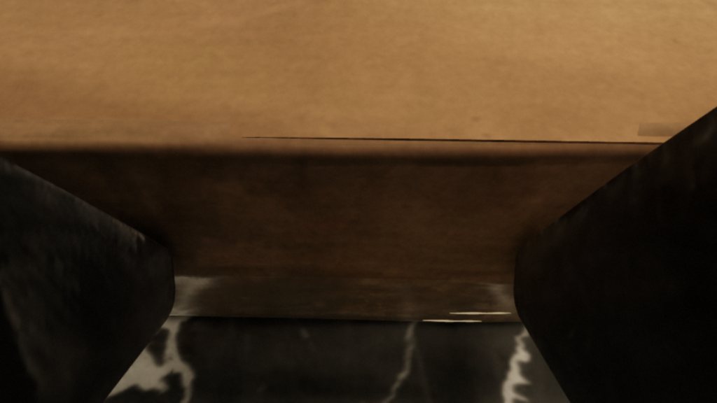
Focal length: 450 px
Q1. For the spot at (x=308, y=341) and the spot at (x=241, y=202), which is farther from the camera?
A1. spot at (x=308, y=341)

Q2. How far is the spot at (x=376, y=293) from me, looking through this camera in meters?
A2. 0.104

Q3. The spot at (x=442, y=161) to the spot at (x=376, y=293), how far in meters?
A3. 0.043

Q4. Which has more distance from the camera: the spot at (x=220, y=185) or the spot at (x=323, y=364)?
A4. spot at (x=323, y=364)

Q5. Check: the spot at (x=414, y=241) nearer than 0.2 m to camera? Reply YES or NO.
A5. YES

